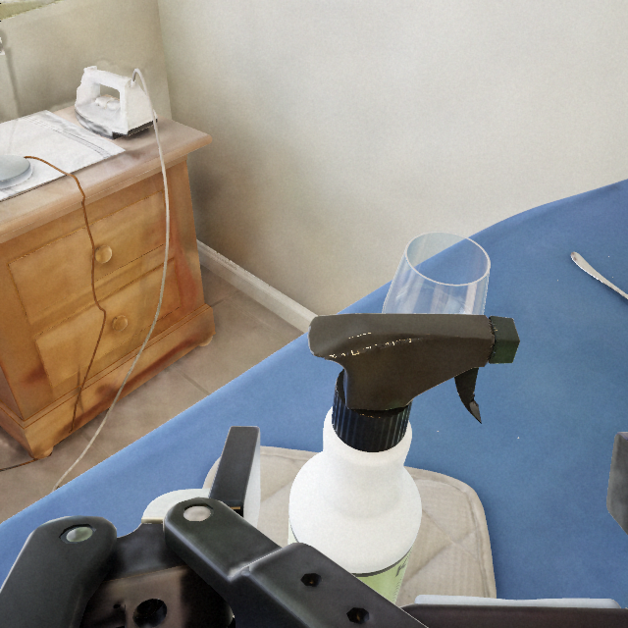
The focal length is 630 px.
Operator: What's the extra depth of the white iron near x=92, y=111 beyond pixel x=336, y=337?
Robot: around 1.23 m
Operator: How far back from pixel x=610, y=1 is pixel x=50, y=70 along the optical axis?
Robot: around 0.64 m
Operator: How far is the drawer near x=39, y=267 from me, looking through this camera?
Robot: around 1.33 m
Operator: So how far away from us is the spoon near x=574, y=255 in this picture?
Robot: around 0.70 m
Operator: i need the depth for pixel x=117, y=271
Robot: around 1.50 m
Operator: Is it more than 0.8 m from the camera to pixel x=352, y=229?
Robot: yep
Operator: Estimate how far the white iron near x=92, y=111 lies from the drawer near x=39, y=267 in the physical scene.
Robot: around 0.41 m
